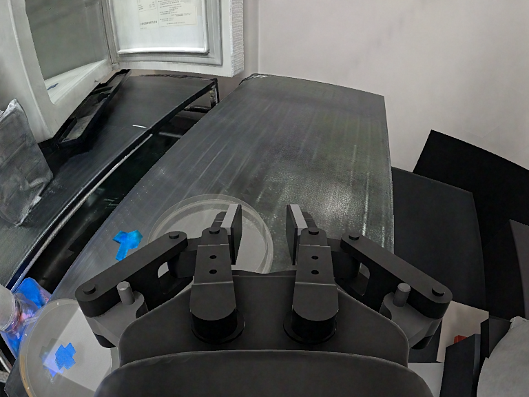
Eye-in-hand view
(1) In camera terms, does the TCP go up or down to point at pixel (36, 103)?
Solution: up
(2) how far sideways is pixel (36, 103) from the tool tip
[millimetres]
Solution: left by 277
(3) What distance along the pointing axis separates the jaws from pixel (23, 213) (millimetres)?
Solution: 45
